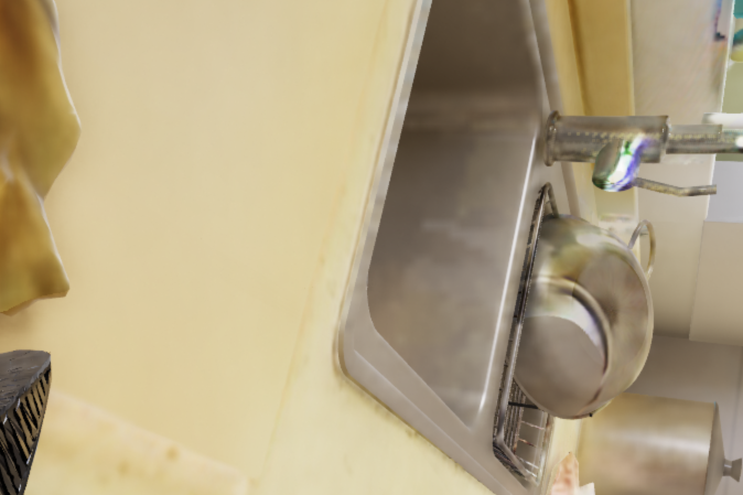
To center the gripper's aim on the spot at [356, 375], which vertical direction in the camera picture?
a) down
b) up
Answer: a
Before approaching the spot at [384, 165], how far must I move horizontally and vertically to be lined up?
a) right 59 millimeters / down 15 millimeters
b) left 59 millimeters / down 15 millimeters
Answer: a
The spot at [373, 229] — how much sideways and how much up or down to line up?
a) right 56 millimeters / up 44 millimeters
b) left 56 millimeters / down 44 millimeters
c) right 56 millimeters / down 44 millimeters
d) left 56 millimeters / up 44 millimeters
Answer: c
sideways offset the spot at [356, 375] vs gripper
a) right 51 millimeters
b) left 51 millimeters
Answer: a
How far should the end effector advance along its axis to be level with the spot at [356, 375]?
a) 194 millimeters
b) 290 millimeters
Answer: a
how far do the fingers have to go forward to get to the spot at [384, 165]
a) 891 millimeters
b) 221 millimeters
c) 444 millimeters
Answer: b
